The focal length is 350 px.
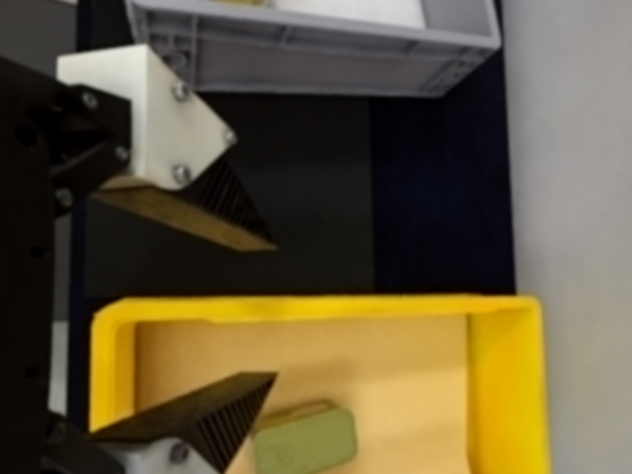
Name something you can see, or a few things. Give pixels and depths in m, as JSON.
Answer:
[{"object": "grey rectangular box", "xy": [278, 52], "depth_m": 0.388}, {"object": "green rectangular tin", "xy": [328, 429], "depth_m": 0.328}]

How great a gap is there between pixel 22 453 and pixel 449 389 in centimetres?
48.0

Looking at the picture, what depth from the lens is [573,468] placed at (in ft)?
1.46

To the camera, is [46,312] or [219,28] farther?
[219,28]

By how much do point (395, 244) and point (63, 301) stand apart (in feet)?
2.26

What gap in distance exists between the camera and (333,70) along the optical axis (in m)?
0.43

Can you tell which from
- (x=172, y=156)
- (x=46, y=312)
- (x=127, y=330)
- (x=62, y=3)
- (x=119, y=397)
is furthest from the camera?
(x=62, y=3)

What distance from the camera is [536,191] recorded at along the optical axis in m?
0.57

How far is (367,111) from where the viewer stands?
0.49 metres

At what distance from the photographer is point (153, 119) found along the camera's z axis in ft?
0.42

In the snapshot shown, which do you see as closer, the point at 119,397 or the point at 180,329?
the point at 119,397

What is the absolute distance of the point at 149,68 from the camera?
12.9cm

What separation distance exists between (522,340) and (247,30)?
17.53 inches

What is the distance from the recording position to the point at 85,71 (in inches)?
5.21

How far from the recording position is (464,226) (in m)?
0.51

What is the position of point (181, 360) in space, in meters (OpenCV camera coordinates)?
(-0.131, 0.127, 0.344)

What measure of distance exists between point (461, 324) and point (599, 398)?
226mm

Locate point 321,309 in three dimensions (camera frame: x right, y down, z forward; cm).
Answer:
(0.7, 6.6, 29.5)
